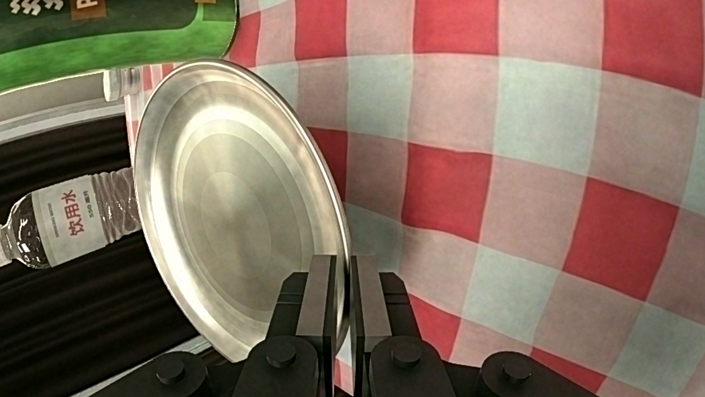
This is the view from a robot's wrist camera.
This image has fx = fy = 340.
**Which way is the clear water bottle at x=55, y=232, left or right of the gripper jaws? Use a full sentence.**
With respect to the fingers, the clear water bottle at x=55, y=232 is located on the left.

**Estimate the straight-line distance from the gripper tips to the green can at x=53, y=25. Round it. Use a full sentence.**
The straight-line distance between the gripper tips and the green can at x=53, y=25 is 8 inches.

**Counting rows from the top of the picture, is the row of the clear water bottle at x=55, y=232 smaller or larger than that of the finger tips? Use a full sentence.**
The row number is smaller for the clear water bottle at x=55, y=232.

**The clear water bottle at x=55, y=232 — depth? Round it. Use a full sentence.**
By my estimate, the clear water bottle at x=55, y=232 is 8 inches from the camera.

